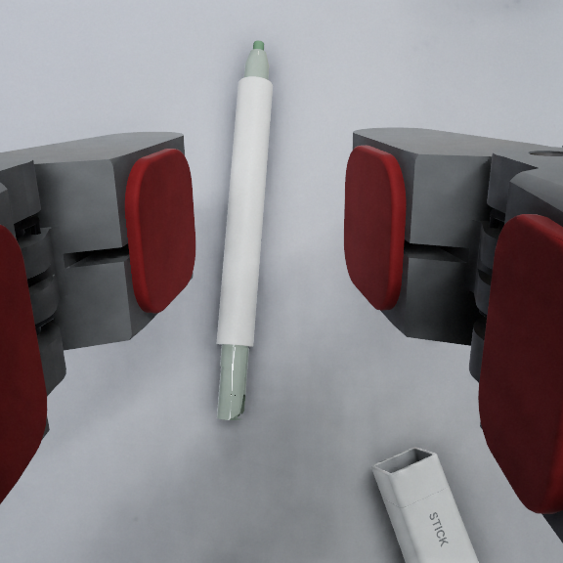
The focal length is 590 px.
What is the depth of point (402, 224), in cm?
10.5
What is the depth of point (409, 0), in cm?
23.4
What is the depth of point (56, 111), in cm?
20.2
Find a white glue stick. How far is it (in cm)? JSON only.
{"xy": [406, 473], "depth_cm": 19.1}
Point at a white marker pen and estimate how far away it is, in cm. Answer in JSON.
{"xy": [236, 364], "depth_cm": 19.3}
